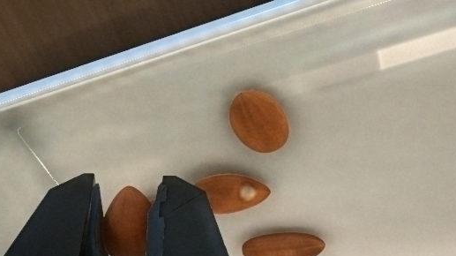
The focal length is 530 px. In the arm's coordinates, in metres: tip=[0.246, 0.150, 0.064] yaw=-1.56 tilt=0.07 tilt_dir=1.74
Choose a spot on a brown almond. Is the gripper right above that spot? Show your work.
Brown almond: pixel (266, 129)
Spot straight below the gripper: (146, 155)
Offset right in the picture ~ 0.030 m
Offset up in the picture ~ 0.013 m
Picture right, in the arm's axes = (cos(yaw), sin(yaw)) = (cos(-1.56), sin(-1.56)) = (0.011, -1.000)
Picture up, in the arm's axes = (-sin(yaw), cos(yaw)) = (1.000, 0.011)
Move = offset right * picture right + offset up * picture up = 0.030 * (0.011, -1.000) + 0.013 * (1.000, 0.011) = (0.013, -0.030) m
Goal = tip + move = (0.246, 0.150) + (0.013, -0.030) = (0.259, 0.120) m
Distance to move = sqrt(0.013**2 + (-0.030)**2) = 0.033 m
Lined up (within 0.02 m)? 0.033 >= 0.02, so no
